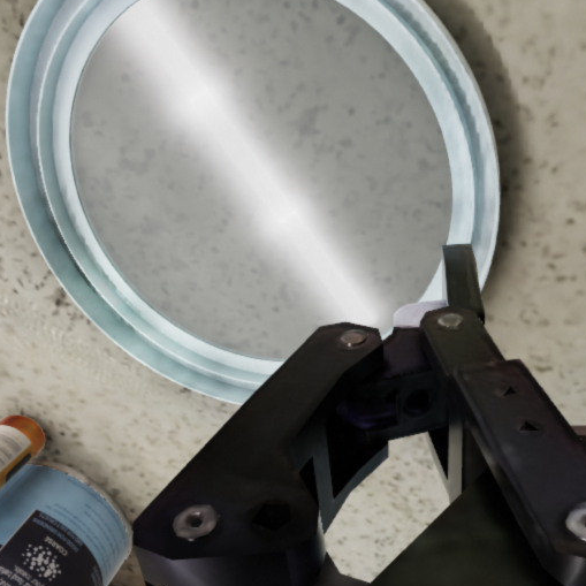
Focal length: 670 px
Is the surface at 395,397 set back farther from the camera than the round lid seen at 218,155? True or false?
False
Depth to the surface at 530,324, please. Use mm.
257
How far is it from the surface at 144,461 over to the round lid seen at 218,155, in mm?
170
the depth at the surface at 529,383, in mm?
96
